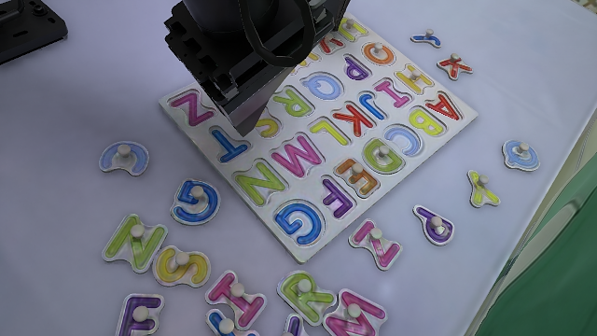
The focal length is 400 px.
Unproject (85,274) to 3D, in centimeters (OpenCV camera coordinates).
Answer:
(-16.6, 8.3, 30.9)

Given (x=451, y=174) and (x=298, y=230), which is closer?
(x=298, y=230)

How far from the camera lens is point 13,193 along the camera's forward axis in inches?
13.17

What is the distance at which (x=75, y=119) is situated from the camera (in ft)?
1.266

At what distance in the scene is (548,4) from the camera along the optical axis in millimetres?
683

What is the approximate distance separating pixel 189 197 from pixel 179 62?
179mm

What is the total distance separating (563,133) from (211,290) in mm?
468

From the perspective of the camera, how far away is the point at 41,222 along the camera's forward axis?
325mm

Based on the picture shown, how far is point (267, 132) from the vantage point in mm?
415

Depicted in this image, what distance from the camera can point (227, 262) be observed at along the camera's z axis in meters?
0.334

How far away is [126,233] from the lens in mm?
329

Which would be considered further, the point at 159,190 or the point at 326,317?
the point at 159,190

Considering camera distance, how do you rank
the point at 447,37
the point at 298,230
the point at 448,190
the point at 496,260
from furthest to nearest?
the point at 447,37, the point at 448,190, the point at 496,260, the point at 298,230

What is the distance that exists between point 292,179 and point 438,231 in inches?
5.93

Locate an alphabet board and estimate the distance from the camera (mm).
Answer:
[321, 116], 436 mm

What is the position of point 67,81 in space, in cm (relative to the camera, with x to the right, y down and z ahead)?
(-23.8, -8.9, 40.9)

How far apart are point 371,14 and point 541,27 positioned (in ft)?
0.954

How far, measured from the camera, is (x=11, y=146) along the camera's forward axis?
1.175 ft
